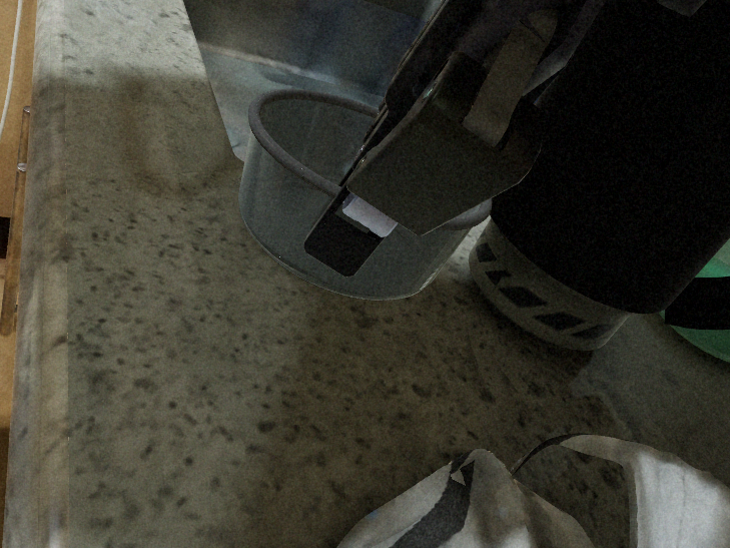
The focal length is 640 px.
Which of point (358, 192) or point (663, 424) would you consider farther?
point (663, 424)

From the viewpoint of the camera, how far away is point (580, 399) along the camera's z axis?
0.296 m

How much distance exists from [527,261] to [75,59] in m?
0.260

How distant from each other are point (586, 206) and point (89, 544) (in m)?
0.211

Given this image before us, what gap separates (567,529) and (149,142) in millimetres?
248

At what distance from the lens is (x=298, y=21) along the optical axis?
2.755 ft

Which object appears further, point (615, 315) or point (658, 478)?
point (615, 315)

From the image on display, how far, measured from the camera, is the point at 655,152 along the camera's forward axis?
242 mm

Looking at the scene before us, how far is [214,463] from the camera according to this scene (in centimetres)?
19.4

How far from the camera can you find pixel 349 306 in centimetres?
27.9

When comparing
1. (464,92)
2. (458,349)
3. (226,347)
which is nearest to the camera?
(464,92)

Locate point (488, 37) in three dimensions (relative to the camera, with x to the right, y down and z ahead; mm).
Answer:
(29, -55, 149)

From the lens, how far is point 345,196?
0.212m

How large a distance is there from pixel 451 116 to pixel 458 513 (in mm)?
117

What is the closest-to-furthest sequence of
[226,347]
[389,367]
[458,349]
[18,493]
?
[18,493], [226,347], [389,367], [458,349]

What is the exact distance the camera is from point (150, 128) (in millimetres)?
323

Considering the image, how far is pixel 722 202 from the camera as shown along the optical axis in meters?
0.250

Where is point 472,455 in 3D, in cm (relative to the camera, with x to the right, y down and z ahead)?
(3.2, 5.5, 19.6)

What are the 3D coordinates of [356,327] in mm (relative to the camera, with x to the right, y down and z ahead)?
(-3, 22, 270)

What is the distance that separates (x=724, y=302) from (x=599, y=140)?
0.117m

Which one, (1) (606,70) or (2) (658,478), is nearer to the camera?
(2) (658,478)

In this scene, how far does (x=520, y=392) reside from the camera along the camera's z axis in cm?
28.2

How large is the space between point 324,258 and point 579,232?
0.111 metres
